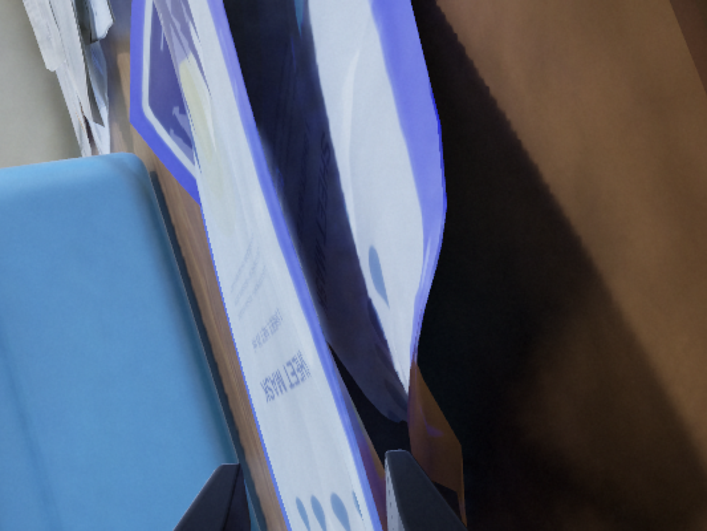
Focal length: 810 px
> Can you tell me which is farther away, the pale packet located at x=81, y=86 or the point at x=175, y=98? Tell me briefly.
The pale packet located at x=81, y=86, by depth.
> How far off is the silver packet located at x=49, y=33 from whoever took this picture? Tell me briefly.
It's 414 millimeters away.
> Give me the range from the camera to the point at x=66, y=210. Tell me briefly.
Roughly 321 millimeters.
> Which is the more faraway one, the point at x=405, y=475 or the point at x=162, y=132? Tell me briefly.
The point at x=162, y=132 is more distant.
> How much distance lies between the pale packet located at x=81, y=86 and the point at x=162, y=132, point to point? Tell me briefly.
roughly 167 millimeters
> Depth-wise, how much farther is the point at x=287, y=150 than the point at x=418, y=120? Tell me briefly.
That's about 69 millimeters.
